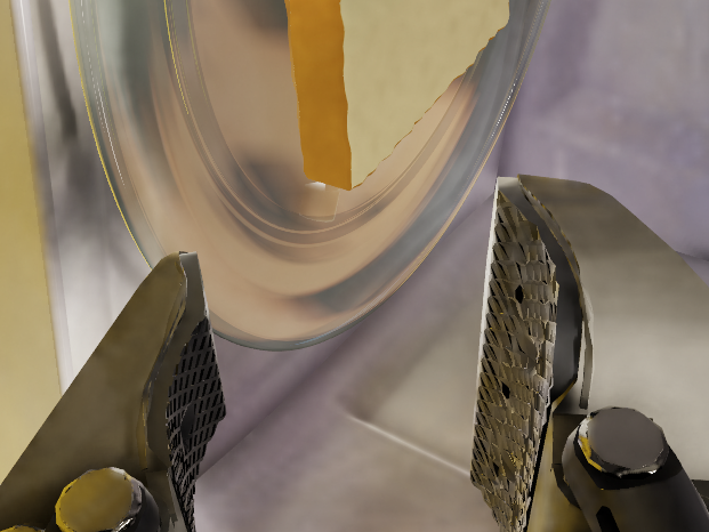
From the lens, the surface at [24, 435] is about 0.186m away.
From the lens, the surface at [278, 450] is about 0.240m away.
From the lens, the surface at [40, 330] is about 0.166m away.
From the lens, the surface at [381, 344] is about 0.285m away.
